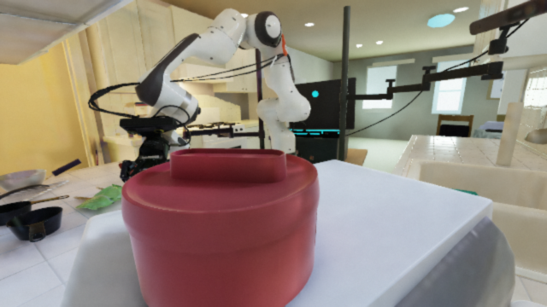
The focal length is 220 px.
Quick one: depth of the beige upright strip at [506, 155]? Use inches. 38.9 inches
Quick one: depth of the point at [424, 216]? Use inches. 7.9 inches
Quick one: depth of the point at [475, 279]? Use inches. 6.6 inches
Quick one: depth of the point at [511, 145]? Use inches. 38.4 inches
Quick one: depth of the red round container at [197, 220]? Use inches. 3.6 inches
